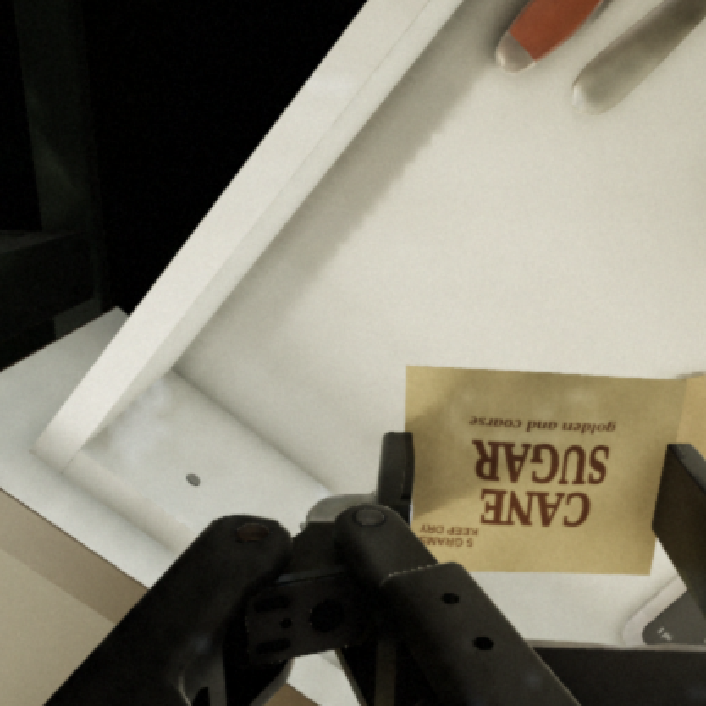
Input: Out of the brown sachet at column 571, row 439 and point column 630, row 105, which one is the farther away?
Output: Point column 630, row 105
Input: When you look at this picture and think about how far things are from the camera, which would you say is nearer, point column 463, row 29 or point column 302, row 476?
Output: Point column 463, row 29
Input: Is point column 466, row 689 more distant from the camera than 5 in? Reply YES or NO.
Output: NO
